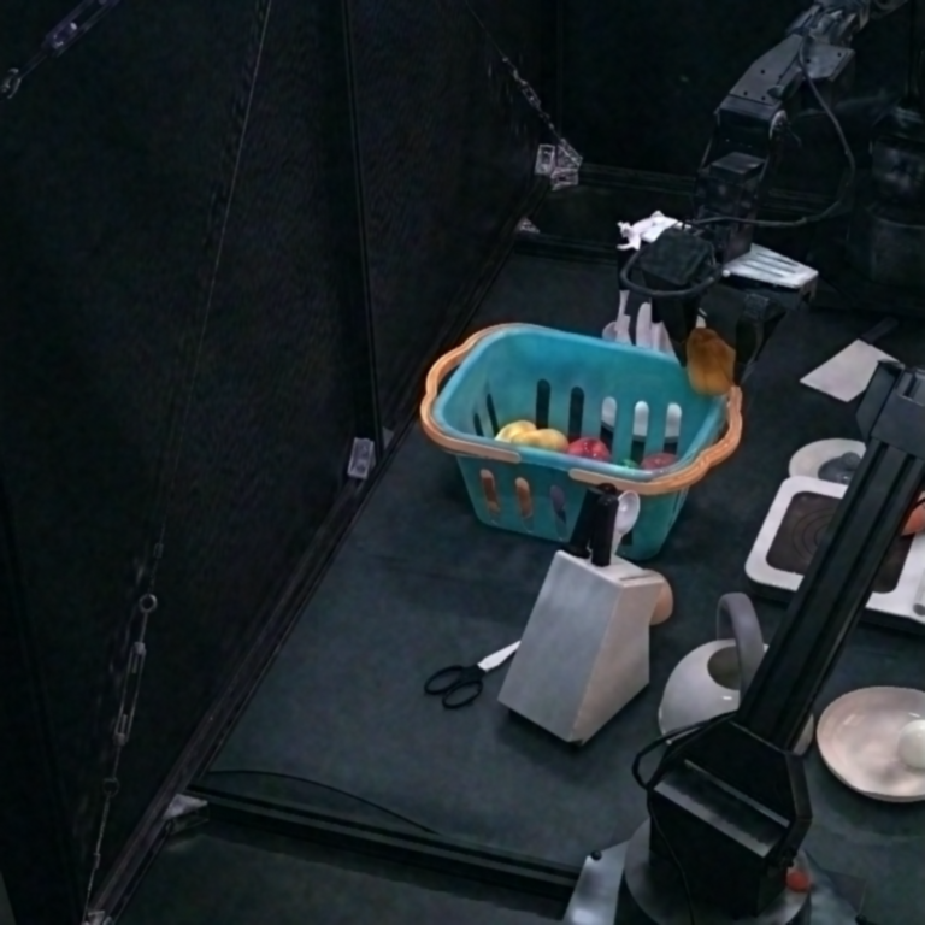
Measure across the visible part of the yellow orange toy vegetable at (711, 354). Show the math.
Actual size ≈ 5.7 cm
Edges: (711, 330), (711, 394)
Apparent size = 394 − 330 = 64 px
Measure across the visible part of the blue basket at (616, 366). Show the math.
Actual size ≈ 26.2 cm
Edges: (421, 402), (707, 469)
Apparent size = √((707 − 421)² + (469 − 402)²) = 294 px
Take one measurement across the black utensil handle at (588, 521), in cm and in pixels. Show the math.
Actual size ≈ 5.6 cm
Edges: (573, 556), (602, 491)
Apparent size = √((602 − 573)² + (556 − 491)²) = 71 px
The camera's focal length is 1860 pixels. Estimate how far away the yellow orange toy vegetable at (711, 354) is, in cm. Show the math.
Depth = focal length × actual size / apparent size = 1860 × 5.7 / 64 = 165.7 cm
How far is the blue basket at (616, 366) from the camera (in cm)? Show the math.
Depth = focal length × actual size / apparent size = 1860 × 26.2 / 294 = 165.8 cm
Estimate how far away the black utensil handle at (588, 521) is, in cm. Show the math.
Depth = focal length × actual size / apparent size = 1860 × 5.6 / 71 = 146.7 cm
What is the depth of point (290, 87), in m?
1.463
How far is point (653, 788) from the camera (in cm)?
122.9
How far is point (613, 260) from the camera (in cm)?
205.1
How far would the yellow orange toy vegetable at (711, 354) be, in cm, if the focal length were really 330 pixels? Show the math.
Depth = focal length × actual size / apparent size = 330 × 5.7 / 64 = 29.4 cm
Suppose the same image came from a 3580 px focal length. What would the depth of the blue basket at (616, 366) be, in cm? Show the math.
Depth = focal length × actual size / apparent size = 3580 × 26.2 / 294 = 319.0 cm
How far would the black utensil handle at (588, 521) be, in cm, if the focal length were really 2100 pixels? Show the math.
Depth = focal length × actual size / apparent size = 2100 × 5.6 / 71 = 165.6 cm
